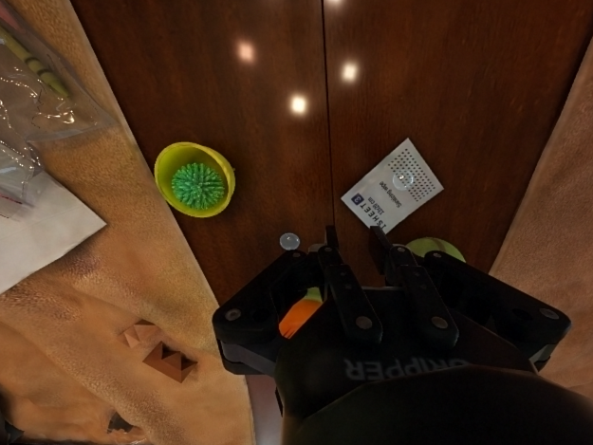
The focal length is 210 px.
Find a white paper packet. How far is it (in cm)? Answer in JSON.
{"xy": [376, 210], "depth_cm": 21.5}
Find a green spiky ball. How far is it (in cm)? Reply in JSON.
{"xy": [196, 184], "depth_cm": 17.5}
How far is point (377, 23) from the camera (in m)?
0.157
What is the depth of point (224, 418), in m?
0.378
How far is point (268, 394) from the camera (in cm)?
36.1
